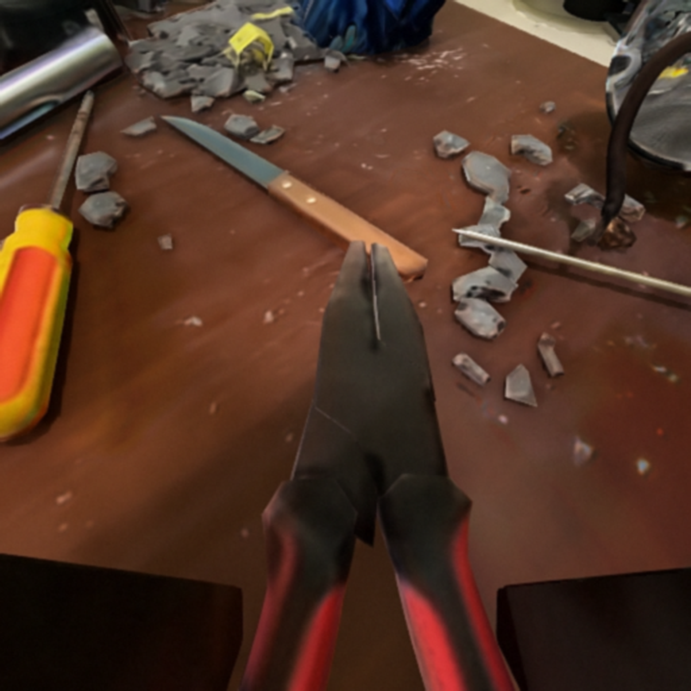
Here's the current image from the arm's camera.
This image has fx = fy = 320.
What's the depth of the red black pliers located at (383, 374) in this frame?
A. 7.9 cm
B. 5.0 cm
A
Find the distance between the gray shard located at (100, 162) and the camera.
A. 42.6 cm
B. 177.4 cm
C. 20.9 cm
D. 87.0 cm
C
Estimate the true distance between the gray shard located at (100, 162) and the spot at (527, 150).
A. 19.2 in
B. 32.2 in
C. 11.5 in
C
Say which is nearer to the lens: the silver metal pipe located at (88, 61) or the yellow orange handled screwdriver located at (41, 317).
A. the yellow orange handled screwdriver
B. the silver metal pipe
A
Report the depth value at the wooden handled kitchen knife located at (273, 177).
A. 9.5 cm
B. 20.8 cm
B
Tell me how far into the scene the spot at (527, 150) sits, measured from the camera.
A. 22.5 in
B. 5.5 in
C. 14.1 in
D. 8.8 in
D
